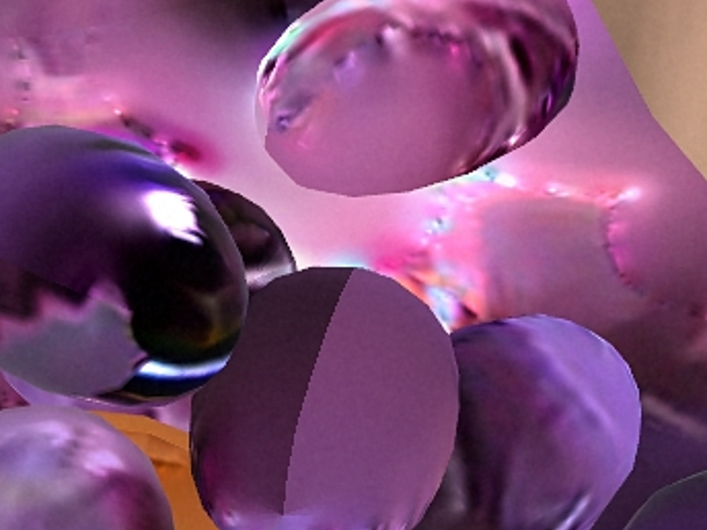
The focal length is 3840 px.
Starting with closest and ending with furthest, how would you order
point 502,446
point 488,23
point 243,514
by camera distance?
point 243,514
point 502,446
point 488,23

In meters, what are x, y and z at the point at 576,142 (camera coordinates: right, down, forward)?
(0.034, -0.019, 0.585)

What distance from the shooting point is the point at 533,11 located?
1.841 ft

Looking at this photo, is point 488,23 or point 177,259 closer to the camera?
point 177,259

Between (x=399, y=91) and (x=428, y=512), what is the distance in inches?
3.06

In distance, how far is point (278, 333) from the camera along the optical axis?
1.551 ft

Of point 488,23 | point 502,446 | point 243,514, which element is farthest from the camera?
point 488,23

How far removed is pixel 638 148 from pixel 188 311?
0.135 meters

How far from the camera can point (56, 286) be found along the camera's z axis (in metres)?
0.465

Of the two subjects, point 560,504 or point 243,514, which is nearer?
point 243,514

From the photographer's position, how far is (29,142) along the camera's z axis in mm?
485

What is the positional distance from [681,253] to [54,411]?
5.31 inches

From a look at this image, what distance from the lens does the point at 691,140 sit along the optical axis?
57.6 centimetres

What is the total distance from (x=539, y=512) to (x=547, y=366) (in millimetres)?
19

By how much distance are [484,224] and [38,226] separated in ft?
0.385

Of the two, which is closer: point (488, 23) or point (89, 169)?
point (89, 169)

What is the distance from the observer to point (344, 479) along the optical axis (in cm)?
46.4

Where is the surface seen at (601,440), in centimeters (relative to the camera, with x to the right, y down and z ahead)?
(3.3, 2.3, 50.7)

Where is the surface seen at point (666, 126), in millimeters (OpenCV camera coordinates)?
(48, -21, 584)

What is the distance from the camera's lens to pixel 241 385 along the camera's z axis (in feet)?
1.537

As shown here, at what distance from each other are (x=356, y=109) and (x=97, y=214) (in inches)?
3.54

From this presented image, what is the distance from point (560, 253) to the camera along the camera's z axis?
1.860 ft

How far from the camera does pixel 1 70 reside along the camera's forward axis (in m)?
0.590
